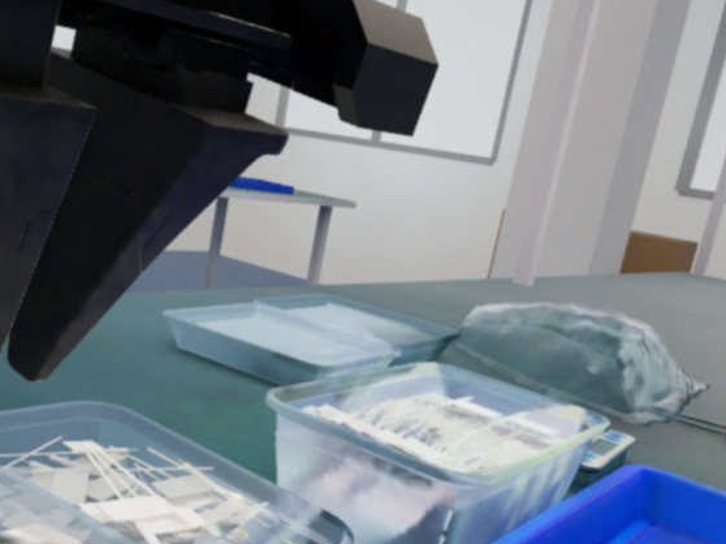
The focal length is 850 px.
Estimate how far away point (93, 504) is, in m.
0.329
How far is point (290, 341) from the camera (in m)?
0.742
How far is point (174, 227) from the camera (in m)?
0.179
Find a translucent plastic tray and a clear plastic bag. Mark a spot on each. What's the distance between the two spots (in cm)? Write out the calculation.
Translucent plastic tray: at (305, 350), depth: about 71.7 cm
Clear plastic bag: at (603, 346), depth: about 69.2 cm
Gap in the image plane: about 24.2 cm
Depth gap = 71.7 - 69.2 = 2.5 cm
Straight-line distance = sqrt(gap in the image plane^2 + depth gap^2) = sqrt(24.2^2 + 2.5^2) = 24.3 cm
